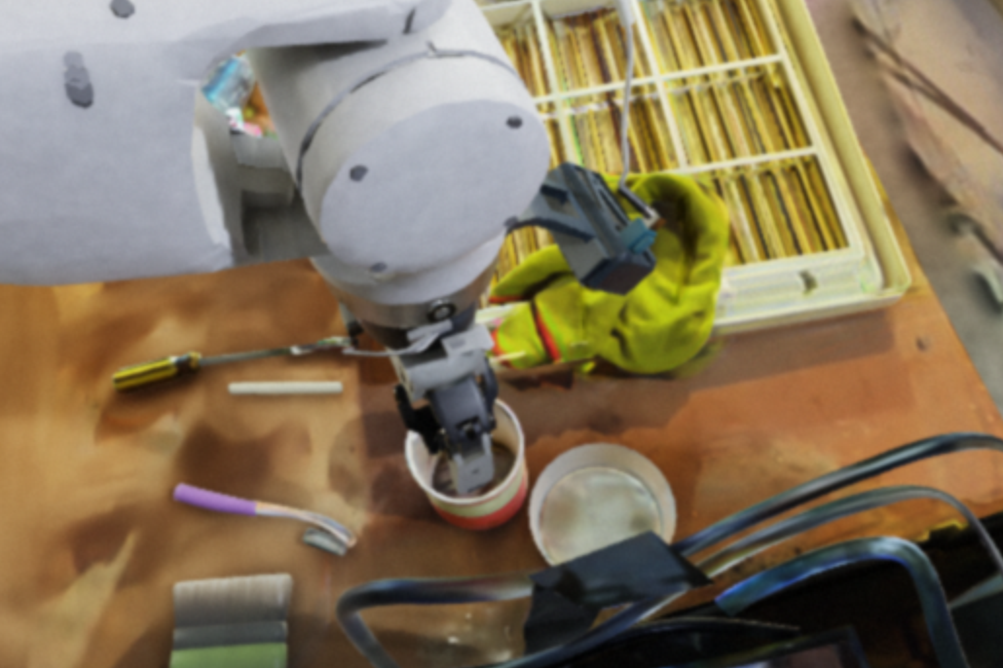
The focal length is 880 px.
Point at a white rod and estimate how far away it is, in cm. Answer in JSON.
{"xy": [250, 386], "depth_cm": 68.0}
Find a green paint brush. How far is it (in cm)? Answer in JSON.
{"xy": [221, 659], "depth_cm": 58.9}
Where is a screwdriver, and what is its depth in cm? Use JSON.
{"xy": [170, 371], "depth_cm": 68.5}
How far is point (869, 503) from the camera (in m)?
0.248
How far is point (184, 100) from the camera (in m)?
0.228
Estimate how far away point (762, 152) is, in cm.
72.6
